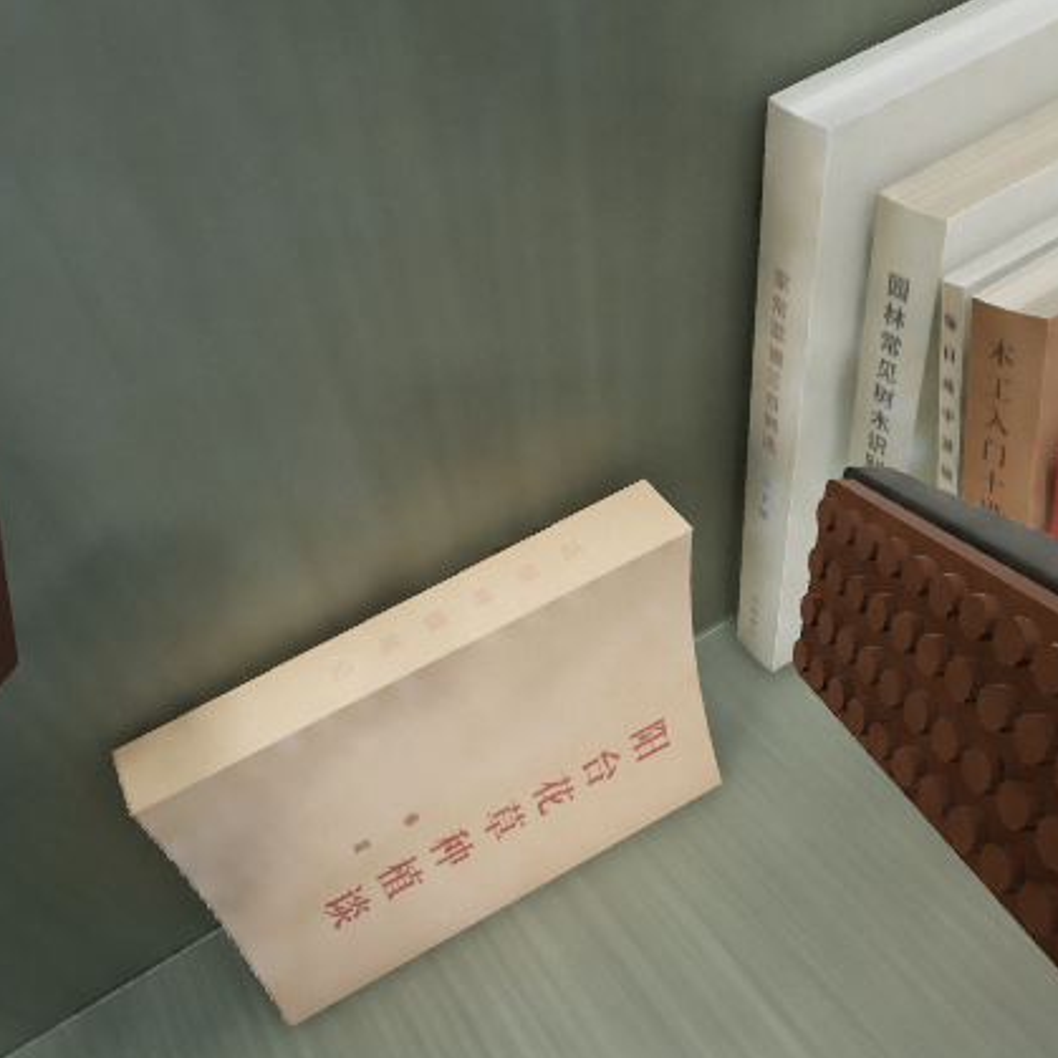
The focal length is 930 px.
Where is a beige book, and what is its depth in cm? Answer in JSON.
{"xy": [306, 847], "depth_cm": 34.0}
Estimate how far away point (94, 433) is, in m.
0.237
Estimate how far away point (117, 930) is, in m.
0.375
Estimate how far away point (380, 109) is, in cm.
22.1
